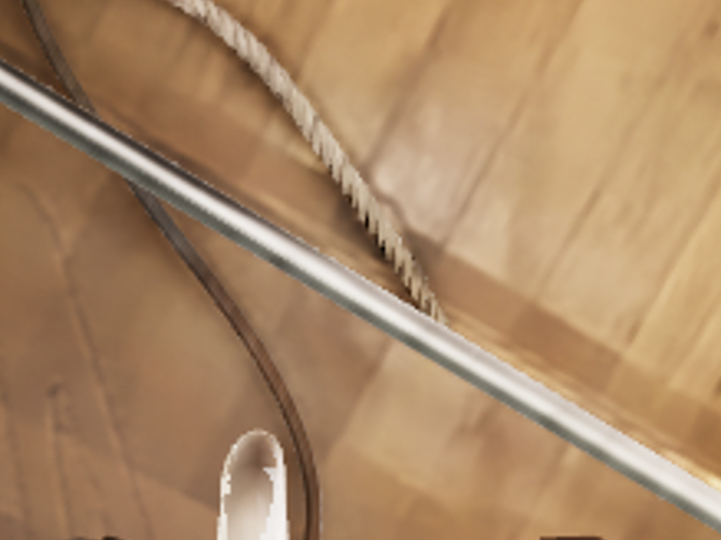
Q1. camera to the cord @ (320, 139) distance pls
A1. 93.6 cm

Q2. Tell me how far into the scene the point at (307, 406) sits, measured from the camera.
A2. 97.5 cm

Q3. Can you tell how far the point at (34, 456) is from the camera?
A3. 97.5 cm

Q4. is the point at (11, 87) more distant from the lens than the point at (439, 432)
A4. nope

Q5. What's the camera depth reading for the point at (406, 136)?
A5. 94.8 cm

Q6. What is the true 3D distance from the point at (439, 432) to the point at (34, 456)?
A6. 20.1 cm

